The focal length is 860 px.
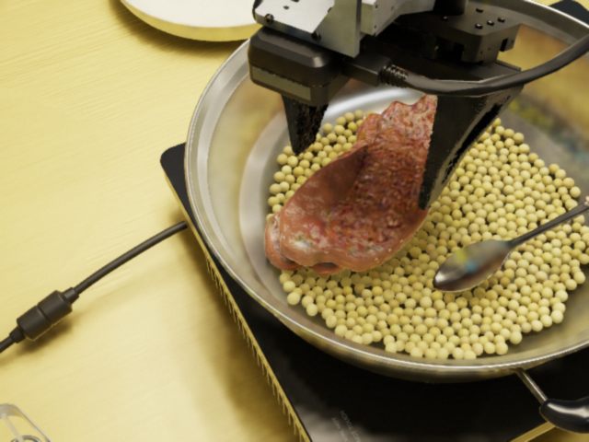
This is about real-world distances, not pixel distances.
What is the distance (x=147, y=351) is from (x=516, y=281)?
0.762ft

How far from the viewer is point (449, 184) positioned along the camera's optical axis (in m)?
0.551

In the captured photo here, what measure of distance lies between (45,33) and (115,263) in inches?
11.07

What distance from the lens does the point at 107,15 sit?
2.448 ft

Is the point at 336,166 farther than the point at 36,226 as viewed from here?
No

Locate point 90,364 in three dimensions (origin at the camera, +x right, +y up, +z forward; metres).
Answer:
(-0.128, -0.090, 0.541)

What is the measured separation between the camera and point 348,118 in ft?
1.873

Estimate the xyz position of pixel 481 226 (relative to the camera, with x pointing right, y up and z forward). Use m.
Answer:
(0.114, -0.003, 0.521)

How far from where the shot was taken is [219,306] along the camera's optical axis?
0.564m

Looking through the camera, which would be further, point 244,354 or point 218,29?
point 218,29

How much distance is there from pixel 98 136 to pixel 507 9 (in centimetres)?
31.6

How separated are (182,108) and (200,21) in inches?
3.90

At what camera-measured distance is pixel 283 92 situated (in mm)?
376

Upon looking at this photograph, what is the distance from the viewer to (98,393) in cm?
52.8

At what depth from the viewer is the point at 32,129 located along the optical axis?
2.184ft

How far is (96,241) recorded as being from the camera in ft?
1.963

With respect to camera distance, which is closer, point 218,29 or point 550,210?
point 550,210

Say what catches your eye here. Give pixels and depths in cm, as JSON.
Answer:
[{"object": "black power cord", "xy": [51, 316], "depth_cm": 53.4}, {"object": "utensil", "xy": [458, 275], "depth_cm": 49.3}]
